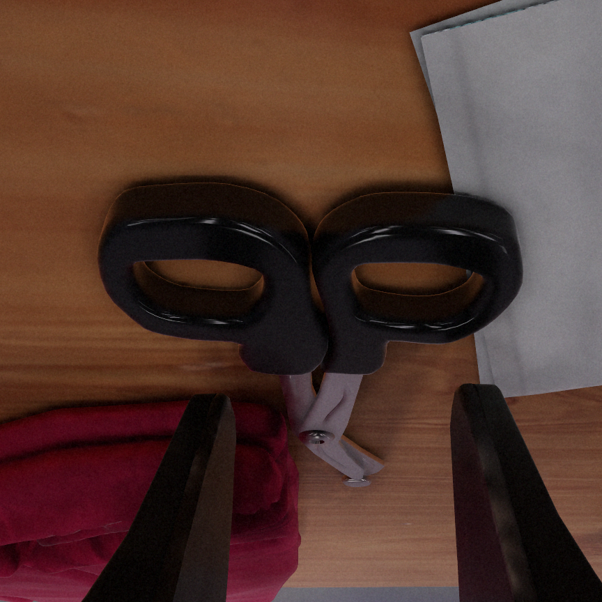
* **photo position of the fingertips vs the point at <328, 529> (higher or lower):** Higher.
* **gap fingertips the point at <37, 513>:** 7.7 cm.
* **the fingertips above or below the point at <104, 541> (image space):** Above.
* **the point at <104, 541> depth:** 16.0 cm.
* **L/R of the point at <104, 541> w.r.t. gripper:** Left.
